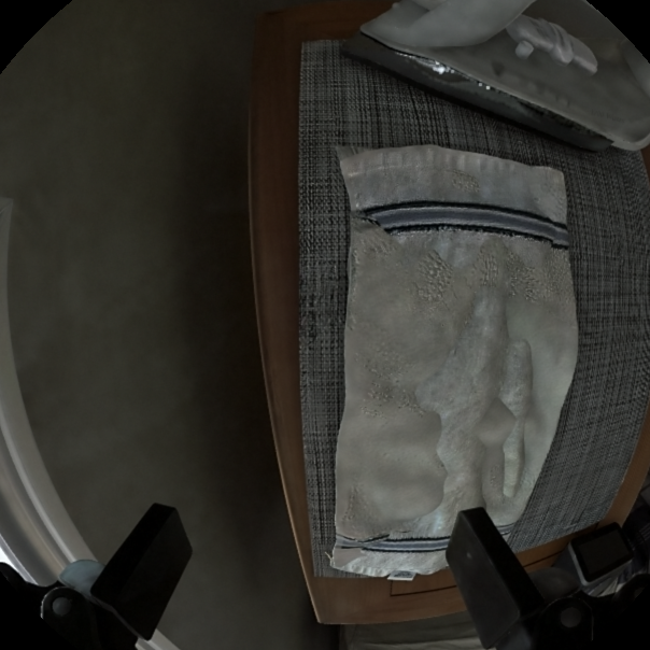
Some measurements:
(1) how far away is the spot at pixel [248, 226] from the camera in this shot
I need it in mm.
Solution: 364
(2) Am I right that the spot at pixel [268, 574] is closer to the camera than the white striped cloth towel at [494, 292], or not? Write 1 for yes and 0 for no.
Solution: 0
(3) camera to the spot at pixel [329, 582] distance pls
I need it in mm.
Solution: 190
(4) Let me know the depth of the spot at pixel [285, 145]. I need it in mm.
Solution: 152
(5) Assess if the spot at pixel [469, 479] is at a larger distance from the camera than the spot at pixel [407, 44]. Write 1 for yes and 0 for no.
Solution: 1
